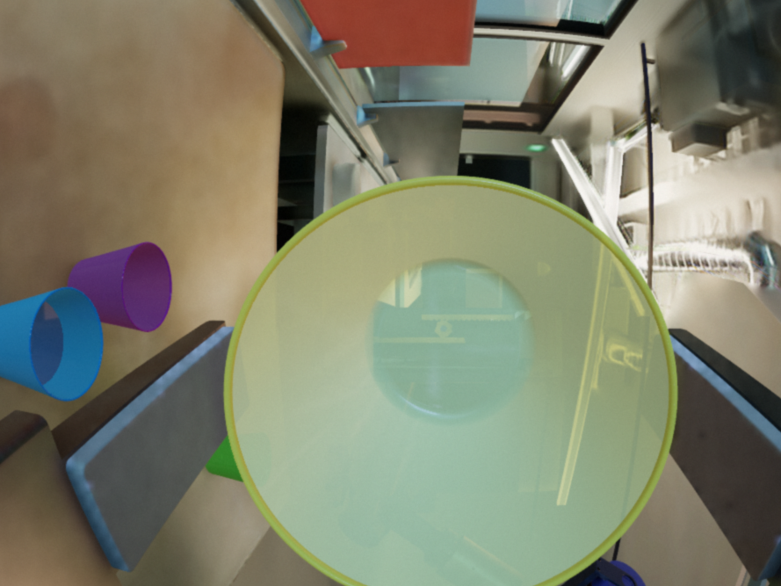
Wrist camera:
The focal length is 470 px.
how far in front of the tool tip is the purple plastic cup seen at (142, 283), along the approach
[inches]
I'd say 11.7in.
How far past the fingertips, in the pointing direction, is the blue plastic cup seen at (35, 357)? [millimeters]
Close to 148mm.
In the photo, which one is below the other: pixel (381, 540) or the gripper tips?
In the photo, pixel (381, 540) is below the gripper tips.
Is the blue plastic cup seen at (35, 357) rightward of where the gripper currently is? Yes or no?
no
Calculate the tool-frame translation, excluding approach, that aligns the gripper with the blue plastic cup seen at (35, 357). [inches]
Move the gripper 11.9in to the left and 2.6in down.
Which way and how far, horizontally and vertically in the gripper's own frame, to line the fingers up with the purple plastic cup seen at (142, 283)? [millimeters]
Shift 295mm to the left and 50mm down.
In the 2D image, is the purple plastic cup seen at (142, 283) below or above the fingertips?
In the 2D image, the purple plastic cup seen at (142, 283) is above the fingertips.
